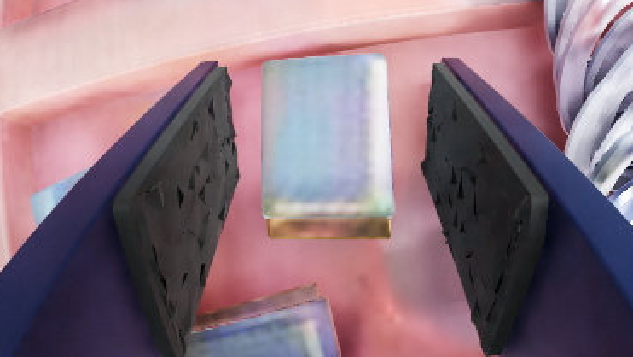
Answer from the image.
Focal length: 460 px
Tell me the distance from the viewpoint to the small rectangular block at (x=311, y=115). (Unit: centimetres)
roughly 9.5cm

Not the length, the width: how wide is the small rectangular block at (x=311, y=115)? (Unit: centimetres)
roughly 2.8cm

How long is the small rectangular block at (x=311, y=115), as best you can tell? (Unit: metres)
roughly 0.039m

